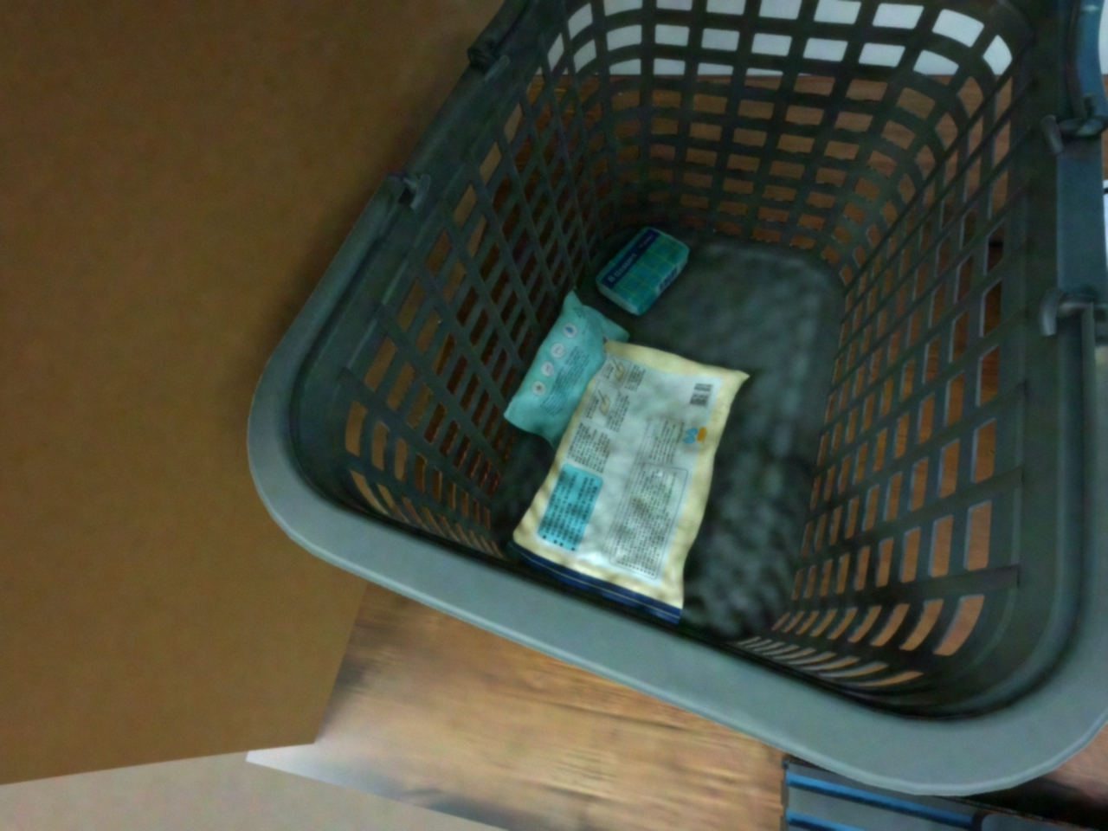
How wide is the small tissue pack at x=638, y=271, for grasping purposes, in millimeters? 56 mm
Length of the small tissue pack at x=638, y=271, in millimeters? 81 mm
What's the length of the vector from the dark grey plastic basket at x=1051, y=414 to the small tissue pack at x=638, y=271, in millimeters? 356 mm
